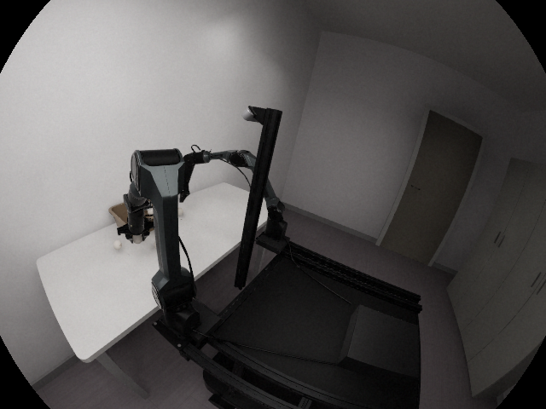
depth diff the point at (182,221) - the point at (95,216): 28 centimetres
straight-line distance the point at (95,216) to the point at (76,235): 13 centimetres
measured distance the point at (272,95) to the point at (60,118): 173 centimetres
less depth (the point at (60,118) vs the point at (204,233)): the point at (60,118)
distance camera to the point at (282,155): 264 centimetres
